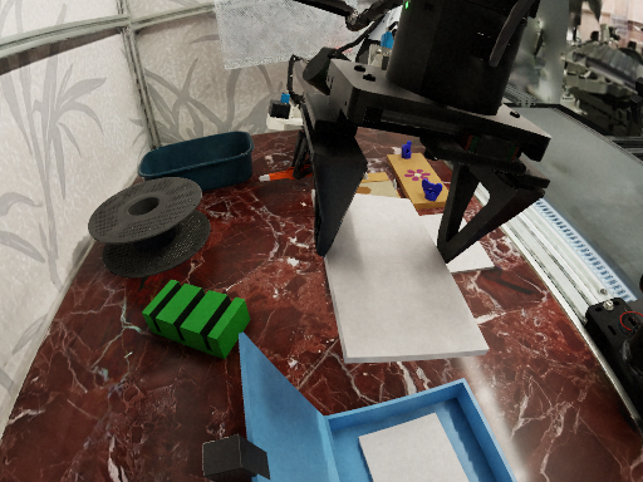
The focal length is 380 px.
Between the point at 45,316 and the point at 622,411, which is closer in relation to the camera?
the point at 622,411

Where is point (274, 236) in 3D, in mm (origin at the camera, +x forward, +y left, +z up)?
(583, 73, 7)

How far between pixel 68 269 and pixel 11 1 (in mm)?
479

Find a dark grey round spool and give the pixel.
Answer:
(163,208)

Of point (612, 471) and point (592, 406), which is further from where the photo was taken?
point (592, 406)

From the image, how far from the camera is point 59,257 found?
0.54 metres

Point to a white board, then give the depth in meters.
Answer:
(383,255), 0.219 meters

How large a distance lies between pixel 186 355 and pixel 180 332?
0.094 feet

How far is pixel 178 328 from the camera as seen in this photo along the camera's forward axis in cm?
40.4

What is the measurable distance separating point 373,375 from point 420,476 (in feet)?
0.40

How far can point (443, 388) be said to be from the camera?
315mm

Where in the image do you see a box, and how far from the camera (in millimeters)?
(294,447), 206 millimeters

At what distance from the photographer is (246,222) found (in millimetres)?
620

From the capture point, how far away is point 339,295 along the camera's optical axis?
0.610 ft

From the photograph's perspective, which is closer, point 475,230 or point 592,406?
point 475,230

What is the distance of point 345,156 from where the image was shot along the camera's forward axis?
5.79 inches

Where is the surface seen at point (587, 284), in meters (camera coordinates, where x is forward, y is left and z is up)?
(0.434, -0.371, -0.064)

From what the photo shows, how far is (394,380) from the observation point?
364 millimetres

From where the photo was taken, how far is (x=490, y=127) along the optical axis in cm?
14.4

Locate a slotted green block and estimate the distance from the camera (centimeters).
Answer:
[206, 320], 39.8 centimeters

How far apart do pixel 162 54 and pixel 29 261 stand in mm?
687

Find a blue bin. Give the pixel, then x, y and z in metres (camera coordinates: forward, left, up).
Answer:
(222, 156), at (0.826, 0.226, 0.194)
